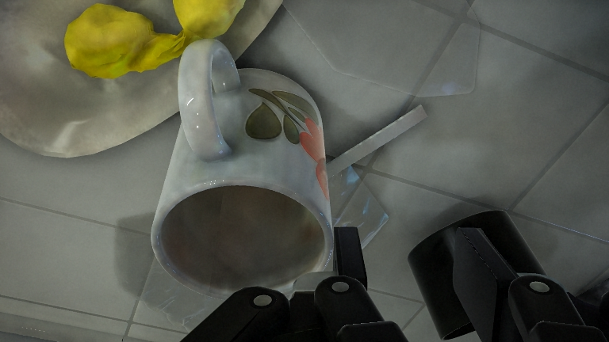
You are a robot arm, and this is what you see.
Question: Give the two-axis move, ignoring depth, that centers the gripper on the white mug located at [269, 164]. Give it in inches.
Answer: 1.9 to the left, 0.5 up

Question: Work out how far left or right the point at [77, 77] is from the claw. Give it in inches.
Answer: 6.3 to the left

Question: distance gripper fingertips→the point at [587, 179]? Give it in inches. Number only.
Answer: 9.6

Question: from the fingertips, is the point at [28, 249] under 20 inches away
Answer: yes

Question: How far forward until the jaws are level with the white mug located at [269, 164]? Give it in inches. Number only.
Answer: 2.4

Question: What's the along-axis gap between the gripper tips and the point at [77, 77]? Give it in inches. Number only.
Answer: 5.4

